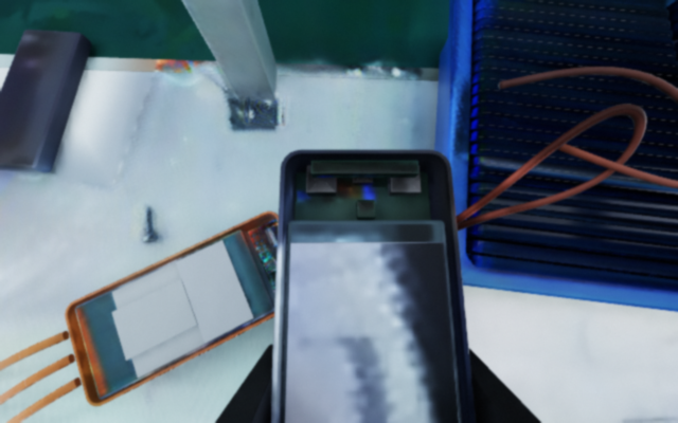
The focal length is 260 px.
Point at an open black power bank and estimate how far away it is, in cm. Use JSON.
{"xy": [355, 341], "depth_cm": 9.0}
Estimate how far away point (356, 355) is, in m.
0.089
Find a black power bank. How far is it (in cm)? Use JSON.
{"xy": [49, 69], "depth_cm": 24.1}
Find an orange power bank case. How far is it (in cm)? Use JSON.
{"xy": [88, 310], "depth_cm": 16.8}
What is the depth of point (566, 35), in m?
0.187
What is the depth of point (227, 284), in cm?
17.1
